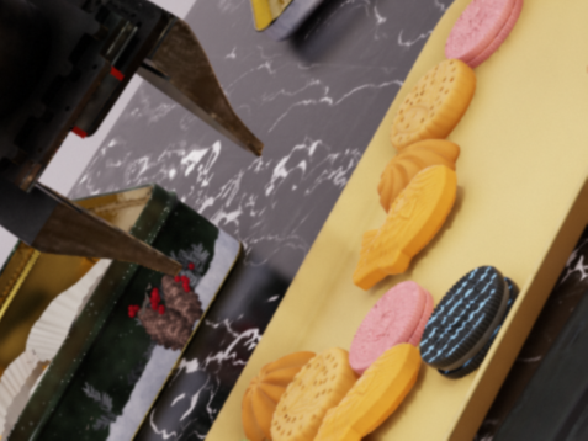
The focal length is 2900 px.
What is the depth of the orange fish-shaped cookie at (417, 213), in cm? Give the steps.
True size ≈ 6.6 cm
Opposite edges: (355, 285), (454, 172)
Size in pixels = √((454 − 355)² + (285 − 172)²) = 150 px
Distance from the camera = focal length × true size ÷ size in pixels = 2900 × 6.6 ÷ 150 = 127.6 cm
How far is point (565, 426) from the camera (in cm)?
103.6
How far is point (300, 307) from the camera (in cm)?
130.0
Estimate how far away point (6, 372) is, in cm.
153.7
